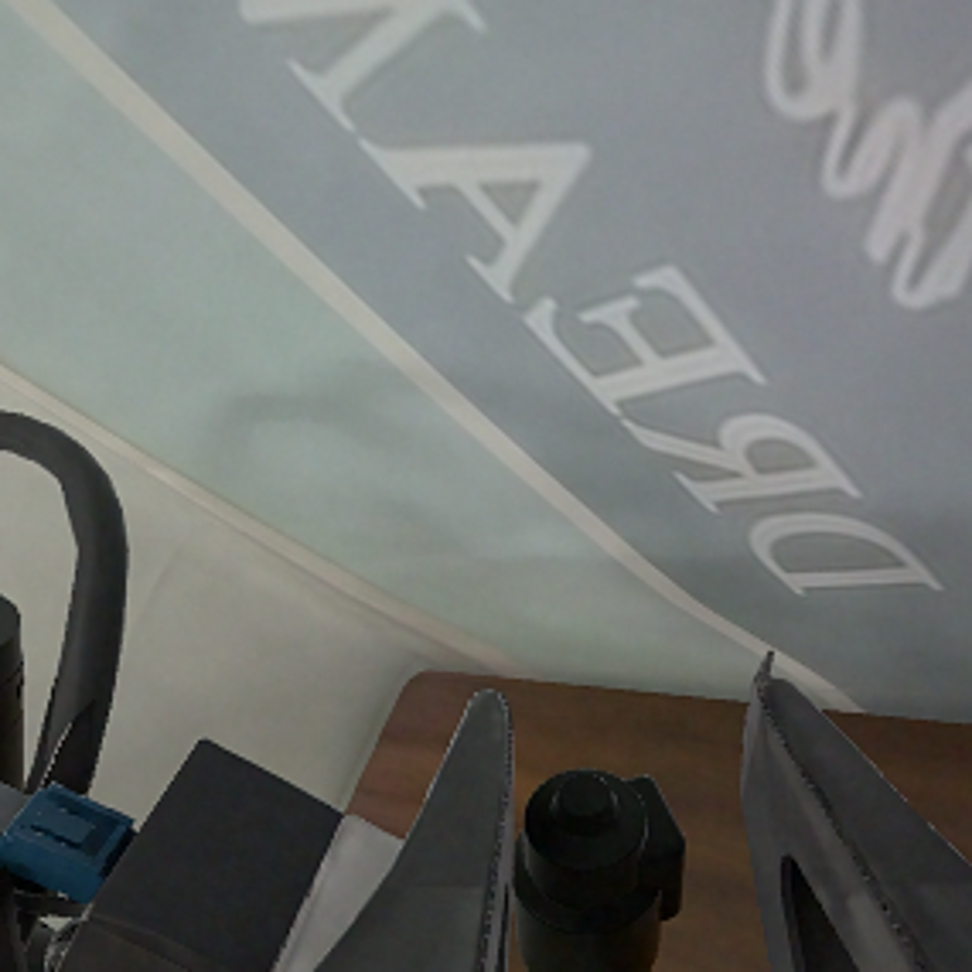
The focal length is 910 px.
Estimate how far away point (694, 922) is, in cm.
37.1
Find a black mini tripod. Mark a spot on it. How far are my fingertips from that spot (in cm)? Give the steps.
Where the fingertips would meet: pixel (628, 720), depth ≈ 10.6 cm
Black mini tripod: pixel (581, 891), depth ≈ 10.2 cm
Forward = object depth - fingertip depth = 10.2 - 10.6 = -0.4 cm
Right of the fingertips ≈ -0.6 cm
Down from the fingertips ≈ 1.9 cm
Distance = √(forward² + right² + down²) = √((-0.4)² + (-0.6)² + 1.9²) = 2.0 cm
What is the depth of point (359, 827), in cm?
13.5
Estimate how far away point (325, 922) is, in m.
0.12
